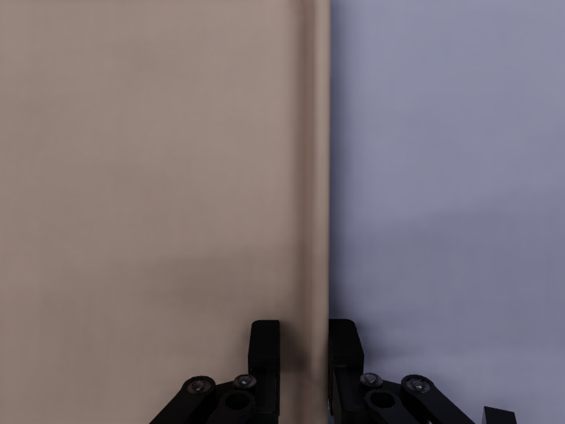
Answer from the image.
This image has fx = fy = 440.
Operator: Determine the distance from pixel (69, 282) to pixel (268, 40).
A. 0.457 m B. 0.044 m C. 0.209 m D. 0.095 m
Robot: D
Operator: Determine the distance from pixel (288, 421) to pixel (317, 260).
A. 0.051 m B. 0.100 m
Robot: A
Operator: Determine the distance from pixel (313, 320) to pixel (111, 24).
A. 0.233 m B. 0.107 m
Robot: B
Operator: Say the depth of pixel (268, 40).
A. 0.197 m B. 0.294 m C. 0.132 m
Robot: C
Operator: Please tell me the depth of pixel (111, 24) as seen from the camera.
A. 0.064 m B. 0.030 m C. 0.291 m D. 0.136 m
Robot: D
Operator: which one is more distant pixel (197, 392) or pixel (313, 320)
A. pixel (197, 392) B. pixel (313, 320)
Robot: B
